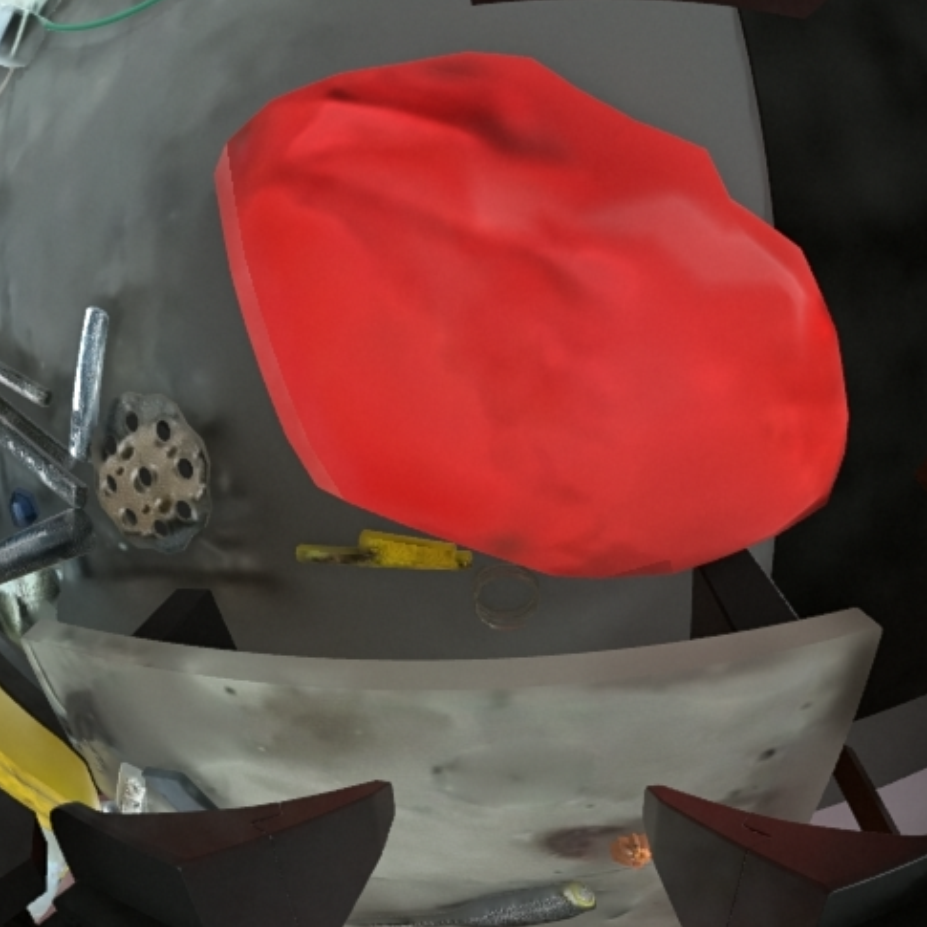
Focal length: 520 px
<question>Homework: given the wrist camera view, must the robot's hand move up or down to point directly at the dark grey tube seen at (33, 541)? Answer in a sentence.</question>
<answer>From the wrist cam's viewpoint, getting the tool on the dark grey tube seen at (33, 541) means going up.</answer>
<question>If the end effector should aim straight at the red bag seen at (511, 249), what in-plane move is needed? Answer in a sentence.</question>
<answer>The alignment correction needed for the red bag in the gripper's own frame is 0.006 meters to the left and 0.169 meters up.</answer>
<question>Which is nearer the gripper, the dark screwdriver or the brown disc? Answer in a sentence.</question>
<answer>Comparing the brown disc with the dark screwdriver, the fingertips are nearer to the dark screwdriver.</answer>
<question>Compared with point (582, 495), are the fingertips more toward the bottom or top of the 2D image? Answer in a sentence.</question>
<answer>The fingertips are closer to the bottom edge than point (582, 495).</answer>
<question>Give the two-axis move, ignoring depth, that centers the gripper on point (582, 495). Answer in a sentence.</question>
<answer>The lateral and vertical move bringing the gripper in line with point (582, 495) is 0.024 meters to the right and 0.073 meters up.</answer>
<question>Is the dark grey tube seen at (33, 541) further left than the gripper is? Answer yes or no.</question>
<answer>Yes</answer>
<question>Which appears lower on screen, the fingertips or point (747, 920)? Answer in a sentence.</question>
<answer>Point (747, 920) is lower in the picture.</answer>
